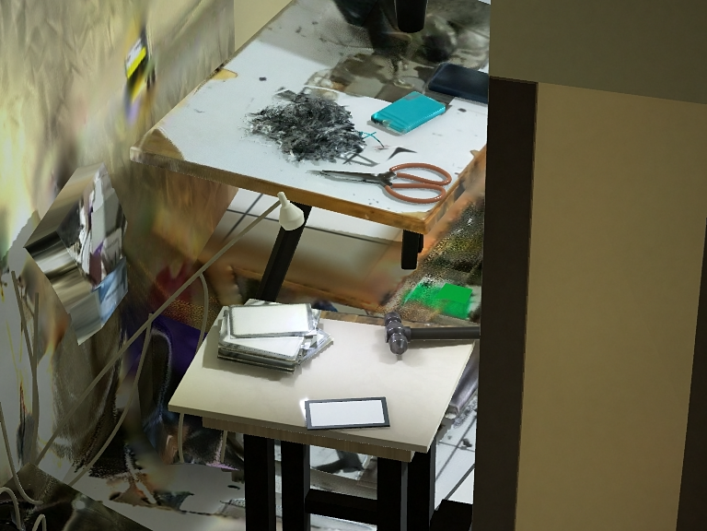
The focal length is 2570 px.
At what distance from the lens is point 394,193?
3826 millimetres

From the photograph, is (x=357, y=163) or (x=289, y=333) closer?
(x=289, y=333)

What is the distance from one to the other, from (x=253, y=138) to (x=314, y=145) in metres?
0.103

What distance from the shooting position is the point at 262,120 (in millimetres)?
4022

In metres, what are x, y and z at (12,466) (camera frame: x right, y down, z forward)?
(-0.514, 0.303, 3.879)

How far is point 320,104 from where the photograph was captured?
4.042 m

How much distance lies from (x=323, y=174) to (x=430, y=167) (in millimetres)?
162

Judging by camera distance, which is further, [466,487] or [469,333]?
[466,487]

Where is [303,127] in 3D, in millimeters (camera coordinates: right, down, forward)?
(-78, -214, 3996)

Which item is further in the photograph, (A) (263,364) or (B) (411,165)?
(B) (411,165)

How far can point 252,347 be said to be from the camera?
364.5 centimetres

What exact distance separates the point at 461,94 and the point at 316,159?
296 mm

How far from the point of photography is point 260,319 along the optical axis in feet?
12.136

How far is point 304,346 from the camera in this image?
3.652m

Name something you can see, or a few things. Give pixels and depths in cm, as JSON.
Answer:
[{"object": "teal card holder", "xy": [393, 115], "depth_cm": 401.2}, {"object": "orange handled scissors", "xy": [361, 176], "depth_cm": 386.9}, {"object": "rectangular panel", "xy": [341, 411], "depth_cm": 355.7}, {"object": "black phone", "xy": [455, 87], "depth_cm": 409.5}]

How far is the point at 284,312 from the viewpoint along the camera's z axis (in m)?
3.713

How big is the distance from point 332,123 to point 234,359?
50.2 cm

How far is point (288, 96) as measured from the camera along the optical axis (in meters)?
4.087
